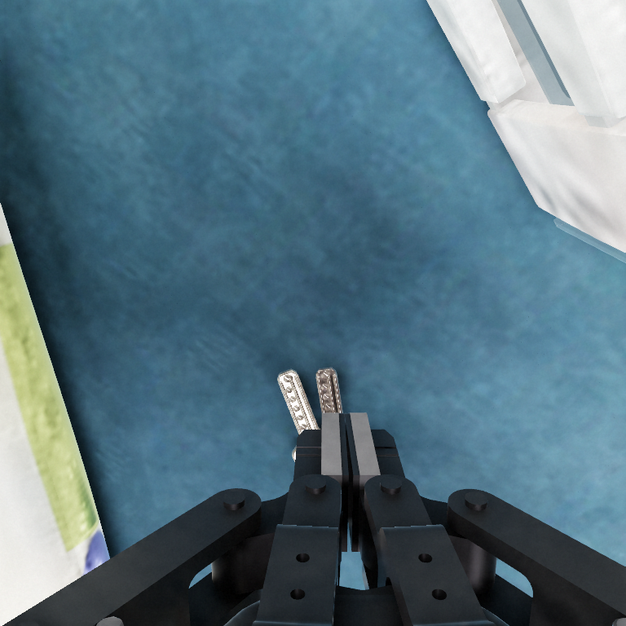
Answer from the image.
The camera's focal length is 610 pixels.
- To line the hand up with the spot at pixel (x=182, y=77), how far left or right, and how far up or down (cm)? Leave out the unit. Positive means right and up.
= -4.6, 10.5
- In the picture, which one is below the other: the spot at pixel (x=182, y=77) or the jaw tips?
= the jaw tips
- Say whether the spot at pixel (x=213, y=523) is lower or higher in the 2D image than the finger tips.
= lower
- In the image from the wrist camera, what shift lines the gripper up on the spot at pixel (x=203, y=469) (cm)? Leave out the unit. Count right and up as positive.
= -4.7, -2.2
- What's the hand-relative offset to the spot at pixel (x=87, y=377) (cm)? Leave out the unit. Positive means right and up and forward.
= -8.3, 1.3, 2.6
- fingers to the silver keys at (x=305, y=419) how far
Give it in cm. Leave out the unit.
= 2.7
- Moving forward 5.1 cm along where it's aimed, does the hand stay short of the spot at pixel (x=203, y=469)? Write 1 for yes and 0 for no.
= 0
